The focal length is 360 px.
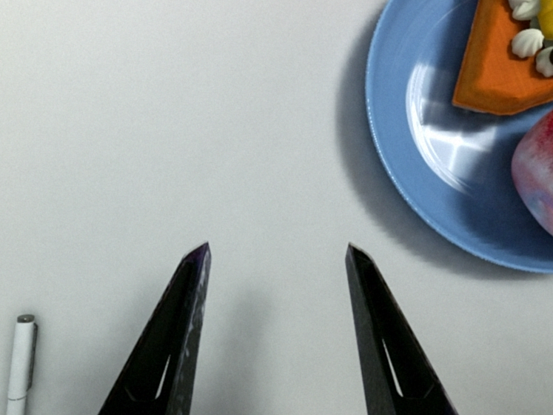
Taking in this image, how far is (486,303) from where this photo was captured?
0.215 metres

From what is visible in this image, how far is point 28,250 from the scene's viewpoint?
22.7 centimetres

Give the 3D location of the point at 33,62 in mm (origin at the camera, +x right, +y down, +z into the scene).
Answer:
(-156, -93, 231)

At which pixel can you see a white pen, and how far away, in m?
(17,398), 0.215 m

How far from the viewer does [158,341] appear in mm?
101

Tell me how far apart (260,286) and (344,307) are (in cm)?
5.2

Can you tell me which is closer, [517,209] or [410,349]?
[410,349]

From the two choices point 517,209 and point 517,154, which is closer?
point 517,154

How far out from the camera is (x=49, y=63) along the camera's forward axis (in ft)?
0.757

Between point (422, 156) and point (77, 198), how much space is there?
21.5 centimetres

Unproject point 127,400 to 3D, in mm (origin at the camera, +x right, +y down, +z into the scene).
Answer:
(-33, 43, 81)

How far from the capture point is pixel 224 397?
219 millimetres

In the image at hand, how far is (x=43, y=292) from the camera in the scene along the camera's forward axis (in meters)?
0.225

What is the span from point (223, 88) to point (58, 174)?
0.118 metres

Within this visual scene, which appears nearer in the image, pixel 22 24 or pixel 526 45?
pixel 526 45

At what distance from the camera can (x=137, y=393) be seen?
9.1 centimetres

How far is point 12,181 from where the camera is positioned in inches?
9.01

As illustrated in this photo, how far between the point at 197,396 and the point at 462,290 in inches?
6.81
